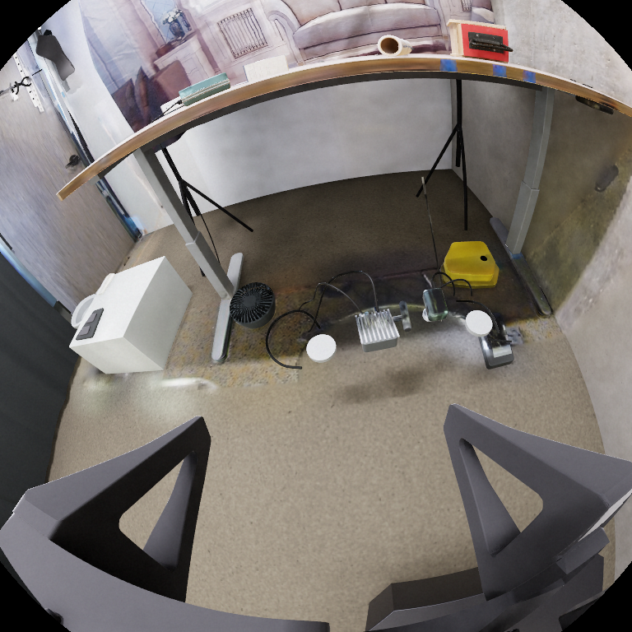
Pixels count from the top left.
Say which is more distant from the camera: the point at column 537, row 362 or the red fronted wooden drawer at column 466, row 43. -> The point at column 537, row 362 is further away.
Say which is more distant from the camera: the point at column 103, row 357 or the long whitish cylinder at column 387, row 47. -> The point at column 103, row 357 is further away.
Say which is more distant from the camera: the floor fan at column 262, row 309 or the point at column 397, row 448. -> The floor fan at column 262, row 309 is further away.
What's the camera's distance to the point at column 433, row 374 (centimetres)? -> About 86.6 centimetres from the camera.
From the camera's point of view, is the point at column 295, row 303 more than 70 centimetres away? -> yes
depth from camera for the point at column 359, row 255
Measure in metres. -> It's 1.285 metres away.
